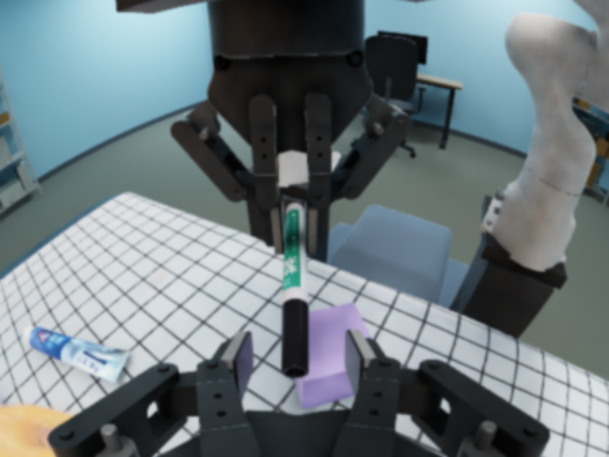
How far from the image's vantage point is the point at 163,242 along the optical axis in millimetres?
479

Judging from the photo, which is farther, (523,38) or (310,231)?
(523,38)

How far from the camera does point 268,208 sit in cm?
17.5

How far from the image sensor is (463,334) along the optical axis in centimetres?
32.7

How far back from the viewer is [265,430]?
6.4 centimetres

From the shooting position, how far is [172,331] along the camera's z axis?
1.087 ft

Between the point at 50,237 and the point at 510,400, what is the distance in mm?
874

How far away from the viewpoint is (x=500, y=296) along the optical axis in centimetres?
45.1

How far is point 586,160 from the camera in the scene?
28.7cm

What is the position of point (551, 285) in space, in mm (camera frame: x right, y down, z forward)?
(433, 85, 391)

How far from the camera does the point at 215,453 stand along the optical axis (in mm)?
45

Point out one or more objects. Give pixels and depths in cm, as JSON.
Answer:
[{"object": "pen", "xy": [297, 275], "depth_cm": 17.3}, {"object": "orange rubber chicken", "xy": [3, 427], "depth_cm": 12.5}]

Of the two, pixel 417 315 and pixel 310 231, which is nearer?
pixel 310 231

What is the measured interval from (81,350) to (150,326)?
100 millimetres

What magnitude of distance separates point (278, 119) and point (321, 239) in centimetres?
8.5

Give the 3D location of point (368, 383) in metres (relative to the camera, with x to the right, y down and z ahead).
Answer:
(0.020, 0.045, 0.079)

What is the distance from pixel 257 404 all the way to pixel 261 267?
20.8cm

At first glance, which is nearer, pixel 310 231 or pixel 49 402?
pixel 310 231
